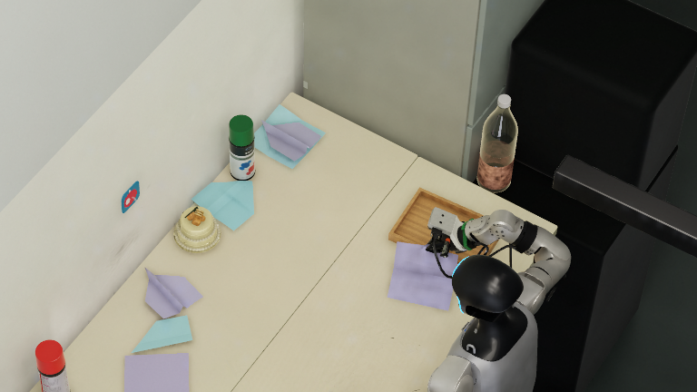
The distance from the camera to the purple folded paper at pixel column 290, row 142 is 475 centimetres.
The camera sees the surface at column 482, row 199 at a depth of 467 centimetres.
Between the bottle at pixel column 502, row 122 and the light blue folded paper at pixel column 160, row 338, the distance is 95 centimetres.
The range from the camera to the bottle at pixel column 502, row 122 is 455 centimetres.
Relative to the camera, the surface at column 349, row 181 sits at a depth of 469 centimetres.
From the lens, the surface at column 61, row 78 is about 381 centimetres away.
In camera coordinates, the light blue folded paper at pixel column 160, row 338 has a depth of 440 centimetres.
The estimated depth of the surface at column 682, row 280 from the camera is 549 centimetres.
